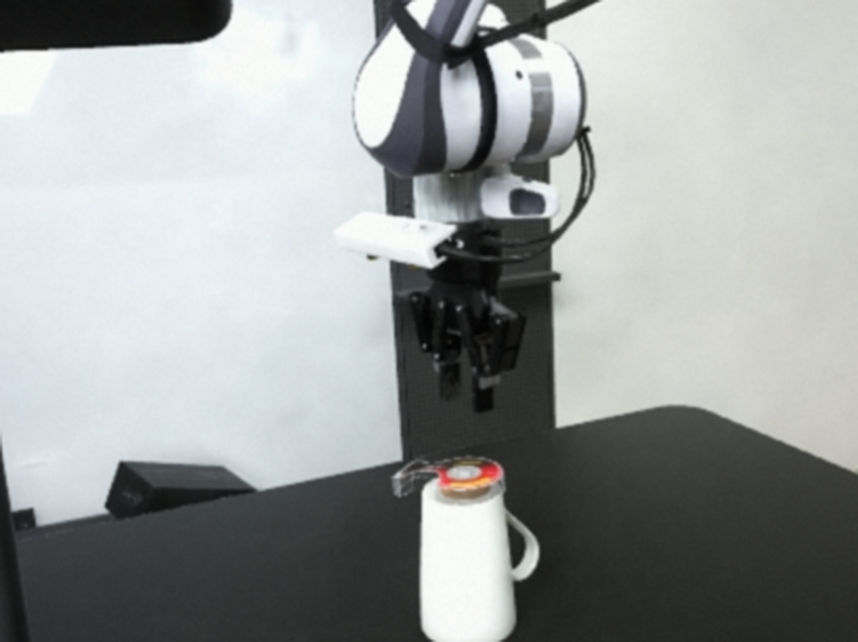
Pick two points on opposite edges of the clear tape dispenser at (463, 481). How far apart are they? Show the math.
Physical size ≈ 9.4 cm
Opposite edges: (392, 481), (503, 481)
Size in the image = 503 - 392 = 111 px
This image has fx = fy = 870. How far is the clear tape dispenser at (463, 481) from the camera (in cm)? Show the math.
Depth = focal length * physical size / size in the image = 870 * 9.4 / 111 = 73.7 cm
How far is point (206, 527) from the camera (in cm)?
98.8
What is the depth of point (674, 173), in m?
1.68
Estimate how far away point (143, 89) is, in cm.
132.7
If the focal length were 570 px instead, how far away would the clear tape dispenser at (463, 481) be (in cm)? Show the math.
Depth = focal length * physical size / size in the image = 570 * 9.4 / 111 = 48.3 cm
